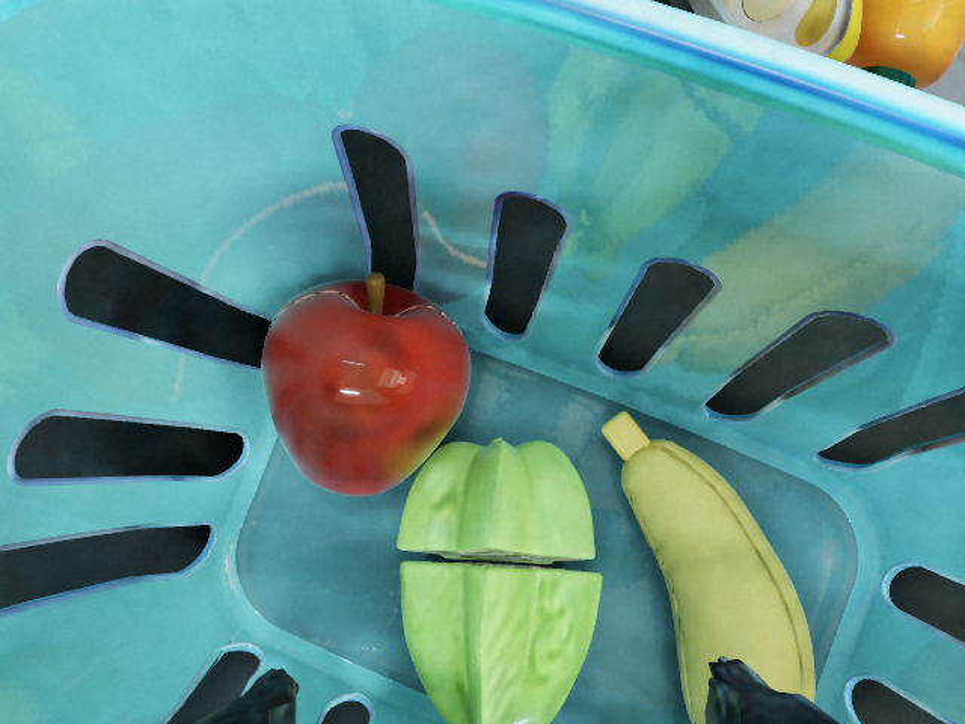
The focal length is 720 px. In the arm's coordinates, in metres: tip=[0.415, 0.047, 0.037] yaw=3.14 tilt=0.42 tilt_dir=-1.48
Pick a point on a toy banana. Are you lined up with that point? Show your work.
Toy banana: at (724, 560)
Going straight down, the gripper lands at: (506, 591)
Offset right in the image: about 0.054 m
Offset up in the image: about 0.004 m
Image right, in the arm's axes = (cos(yaw), sin(yaw)) = (cos(3.14), sin(3.14)) = (-1.000, 0.002)
Image up, in the arm's axes = (-sin(yaw), cos(yaw)) = (-0.002, -1.000)
Move = offset right * image right + offset up * image up = 0.054 * (-1.000, 0.002) + 0.004 * (-0.002, -1.000) = (-0.054, -0.004) m
Target = tip + move = (0.415, 0.047) + (-0.054, -0.004) = (0.361, 0.043) m
Distance to move = sqrt((-0.054)^2 + (-0.004)^2) = 0.054 m
Lined up (within 0.02 m)? 0.054 >= 0.02, so no
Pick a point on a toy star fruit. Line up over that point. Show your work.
Toy star fruit: at (456, 486)
Going straight down, the gripper lands at: (506, 591)
Offset right in the image: about -0.013 m
Offset up in the image: about 0.022 m
Image right, in the arm's axes = (cos(yaw), sin(yaw)) = (cos(3.14), sin(3.14)) = (-1.000, 0.002)
Image up, in the arm's axes = (-sin(yaw), cos(yaw)) = (-0.002, -1.000)
Move = offset right * image right + offset up * image up = -0.013 * (-1.000, 0.002) + 0.022 * (-0.002, -1.000) = (0.013, -0.022) m
Target = tip + move = (0.415, 0.047) + (0.013, -0.022) = (0.428, 0.025) m
Distance to move = sqrt(0.013^2 + (-0.022)^2) = 0.026 m
Lined up to begin with (within 0.02 m)? 0.026 >= 0.02, so no
